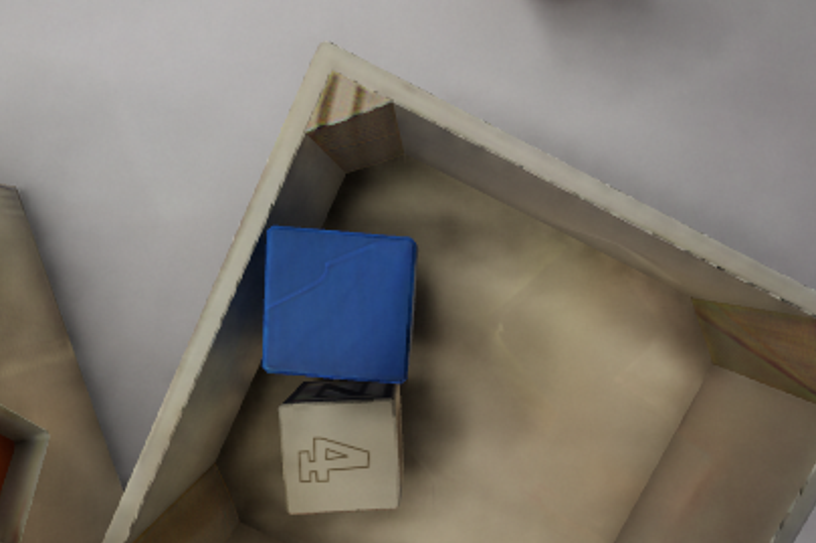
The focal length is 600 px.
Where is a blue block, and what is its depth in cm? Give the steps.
Pixel: (320, 330)
Endpoints: (265, 298), (413, 311)
Size in pixels = √((413 − 265)² + (311 − 298)²) = 149 px
True size ≈ 2.9 cm
Depth = focal length × true size ÷ size in pixels = 600 × 2.9 ÷ 149 = 11.7 cm
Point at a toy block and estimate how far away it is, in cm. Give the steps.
Pixel: (330, 465)
Endpoints: (280, 449), (401, 442)
Size in pixels = √((401 − 280)² + (449 − 442)²) = 121 px
True size ≈ 3.0 cm
Depth = focal length × true size ÷ size in pixels = 600 × 3.0 ÷ 121 = 14.9 cm
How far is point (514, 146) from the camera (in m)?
0.115
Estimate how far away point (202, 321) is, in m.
0.119
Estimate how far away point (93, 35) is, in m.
0.170
